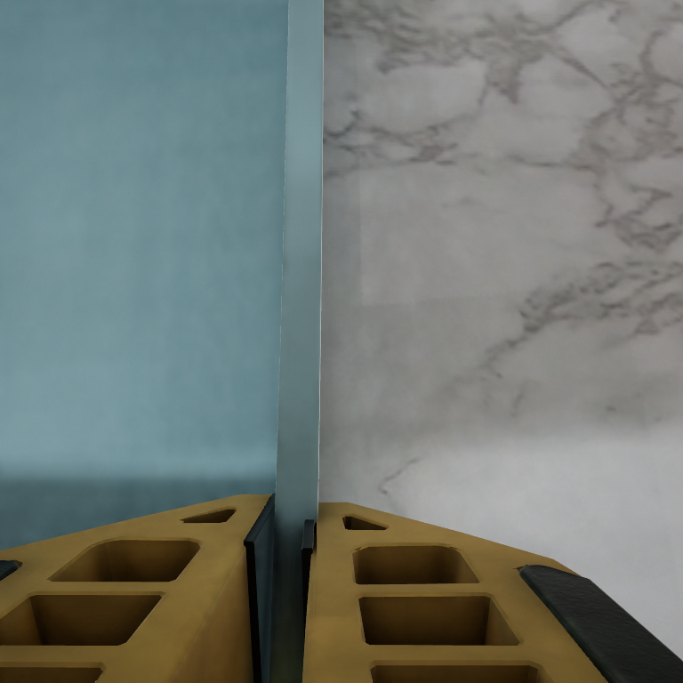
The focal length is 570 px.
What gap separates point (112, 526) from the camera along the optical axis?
0.065 meters

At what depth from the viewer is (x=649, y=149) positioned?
17.0 cm

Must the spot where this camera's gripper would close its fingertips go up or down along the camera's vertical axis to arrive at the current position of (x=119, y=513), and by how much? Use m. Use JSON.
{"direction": "down", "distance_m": 0.019}

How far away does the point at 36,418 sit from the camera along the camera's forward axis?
160 mm

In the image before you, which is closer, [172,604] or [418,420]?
[172,604]

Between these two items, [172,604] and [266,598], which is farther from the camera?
[266,598]

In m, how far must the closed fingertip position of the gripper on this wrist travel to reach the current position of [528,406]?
0.089

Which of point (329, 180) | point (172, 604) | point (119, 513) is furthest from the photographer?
point (329, 180)

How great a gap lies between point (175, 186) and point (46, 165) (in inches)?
1.68

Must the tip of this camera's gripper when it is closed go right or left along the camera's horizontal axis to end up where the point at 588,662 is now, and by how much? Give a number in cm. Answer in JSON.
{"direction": "right", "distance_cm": 2.3}

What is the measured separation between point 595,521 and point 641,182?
0.098 meters

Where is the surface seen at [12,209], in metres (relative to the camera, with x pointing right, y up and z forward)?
(-0.102, 0.041, 0.176)

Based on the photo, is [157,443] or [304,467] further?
[157,443]

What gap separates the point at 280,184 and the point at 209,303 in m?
0.042

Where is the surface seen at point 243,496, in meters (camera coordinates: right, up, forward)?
(-0.013, -0.021, 0.078)

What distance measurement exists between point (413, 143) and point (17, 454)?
14.7cm

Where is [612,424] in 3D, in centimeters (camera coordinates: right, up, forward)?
(7.2, -2.2, 15.2)

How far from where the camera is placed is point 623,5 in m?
0.183

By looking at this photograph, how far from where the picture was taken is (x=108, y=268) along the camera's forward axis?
0.556 feet

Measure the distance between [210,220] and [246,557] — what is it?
0.128 m

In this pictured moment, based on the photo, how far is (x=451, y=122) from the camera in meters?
0.177

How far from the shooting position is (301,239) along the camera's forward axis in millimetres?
80

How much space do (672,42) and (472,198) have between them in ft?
0.270

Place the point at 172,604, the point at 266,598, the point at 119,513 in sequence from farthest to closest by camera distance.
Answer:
the point at 119,513 > the point at 266,598 > the point at 172,604

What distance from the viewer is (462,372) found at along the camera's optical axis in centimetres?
15.9

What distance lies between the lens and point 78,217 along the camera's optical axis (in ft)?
0.571

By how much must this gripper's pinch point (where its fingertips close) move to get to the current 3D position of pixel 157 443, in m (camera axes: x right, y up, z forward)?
(-0.043, -0.001, 0.069)
